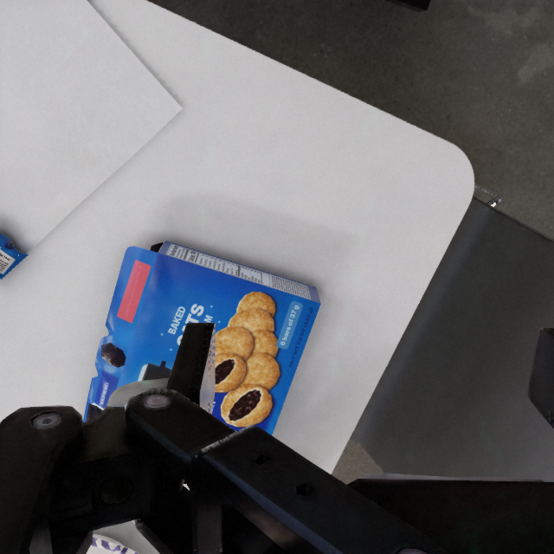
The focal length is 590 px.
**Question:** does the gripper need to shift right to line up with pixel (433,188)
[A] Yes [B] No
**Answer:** [A] Yes

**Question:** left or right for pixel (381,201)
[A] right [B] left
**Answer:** [A] right

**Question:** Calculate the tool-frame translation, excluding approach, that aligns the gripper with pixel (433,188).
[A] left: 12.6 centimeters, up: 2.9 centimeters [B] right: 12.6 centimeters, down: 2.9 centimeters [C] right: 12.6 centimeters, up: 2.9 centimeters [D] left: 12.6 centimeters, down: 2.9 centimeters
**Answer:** [B] right: 12.6 centimeters, down: 2.9 centimeters

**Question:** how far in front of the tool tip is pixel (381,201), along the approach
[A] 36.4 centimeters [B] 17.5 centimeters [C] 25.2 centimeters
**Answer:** [A] 36.4 centimeters

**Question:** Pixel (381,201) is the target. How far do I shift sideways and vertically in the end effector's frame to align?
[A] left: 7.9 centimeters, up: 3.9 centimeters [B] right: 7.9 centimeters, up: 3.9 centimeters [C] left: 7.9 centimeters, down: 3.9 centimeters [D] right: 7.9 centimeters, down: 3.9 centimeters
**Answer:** [D] right: 7.9 centimeters, down: 3.9 centimeters

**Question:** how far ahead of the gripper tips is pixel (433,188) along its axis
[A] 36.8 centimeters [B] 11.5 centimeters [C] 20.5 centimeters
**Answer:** [A] 36.8 centimeters

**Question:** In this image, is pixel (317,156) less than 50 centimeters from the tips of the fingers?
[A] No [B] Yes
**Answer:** [B] Yes

